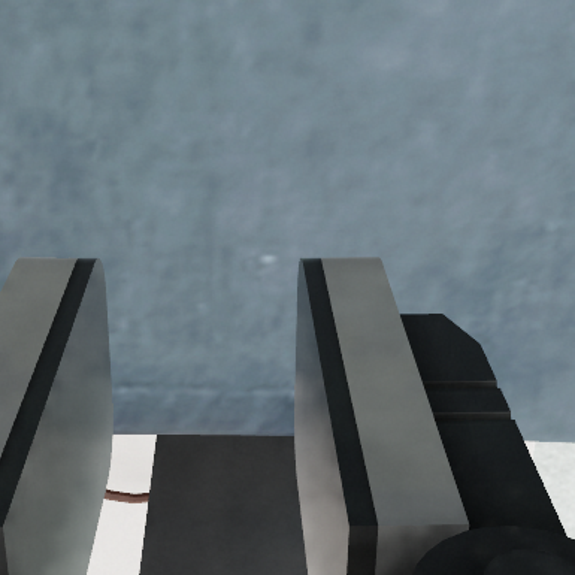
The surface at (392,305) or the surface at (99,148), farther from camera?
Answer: the surface at (99,148)
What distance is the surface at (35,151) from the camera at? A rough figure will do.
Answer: 9 inches
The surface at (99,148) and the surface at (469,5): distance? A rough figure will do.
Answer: 3 inches
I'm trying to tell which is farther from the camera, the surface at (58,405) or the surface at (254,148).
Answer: the surface at (254,148)
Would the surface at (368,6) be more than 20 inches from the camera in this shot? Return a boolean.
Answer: false
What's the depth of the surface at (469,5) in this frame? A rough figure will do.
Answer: 9 inches
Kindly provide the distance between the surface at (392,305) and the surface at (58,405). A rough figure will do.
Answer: 1 inch
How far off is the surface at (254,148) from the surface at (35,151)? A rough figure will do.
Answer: 2 inches
